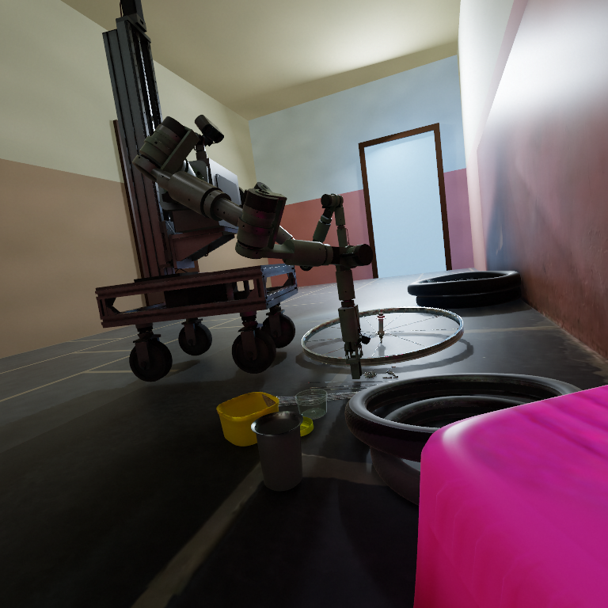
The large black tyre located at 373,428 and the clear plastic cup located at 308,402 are 0.268m apart.
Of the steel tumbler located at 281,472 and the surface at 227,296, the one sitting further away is the surface at 227,296.
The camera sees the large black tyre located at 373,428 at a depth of 0.573m.
